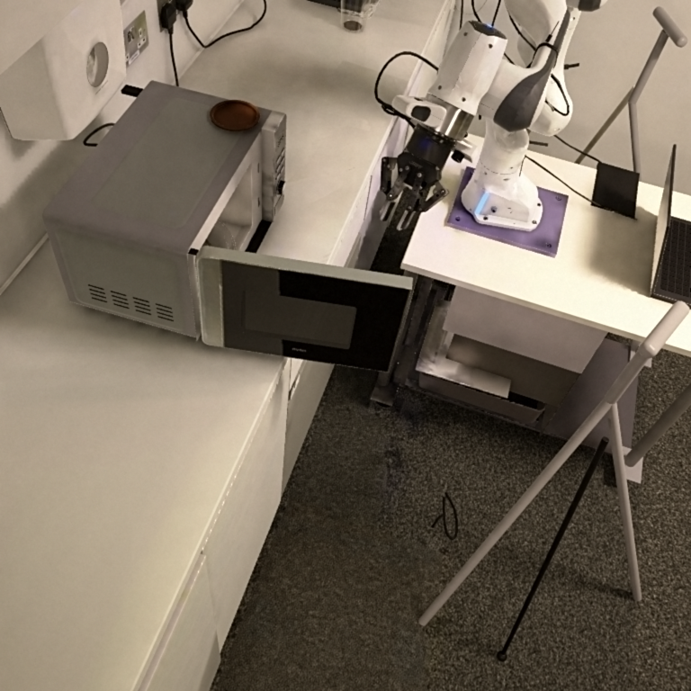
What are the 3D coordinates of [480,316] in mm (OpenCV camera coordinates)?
(373, -81, 1994)

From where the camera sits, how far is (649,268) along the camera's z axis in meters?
1.918

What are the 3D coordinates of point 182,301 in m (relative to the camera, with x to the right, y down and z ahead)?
(-0.294, -0.079, 1.293)

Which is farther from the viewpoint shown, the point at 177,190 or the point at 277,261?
the point at 177,190

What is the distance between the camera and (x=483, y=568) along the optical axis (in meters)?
2.121

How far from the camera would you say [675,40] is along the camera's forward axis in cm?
206.2

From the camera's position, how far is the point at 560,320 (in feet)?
6.255

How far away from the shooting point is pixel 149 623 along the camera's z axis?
107.8 centimetres

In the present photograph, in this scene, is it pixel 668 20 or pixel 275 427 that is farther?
pixel 668 20

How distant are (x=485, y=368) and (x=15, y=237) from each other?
1.344 meters

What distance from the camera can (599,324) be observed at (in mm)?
1790

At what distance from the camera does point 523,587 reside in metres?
2.097

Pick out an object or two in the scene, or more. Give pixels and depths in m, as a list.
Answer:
- silver microwave (201,169): 1.316 m

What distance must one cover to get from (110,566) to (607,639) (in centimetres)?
151.7

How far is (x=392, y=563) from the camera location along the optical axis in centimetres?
210.0

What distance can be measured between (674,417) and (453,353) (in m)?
0.649

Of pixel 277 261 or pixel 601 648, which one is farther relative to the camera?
pixel 601 648

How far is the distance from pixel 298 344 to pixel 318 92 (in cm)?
90.1
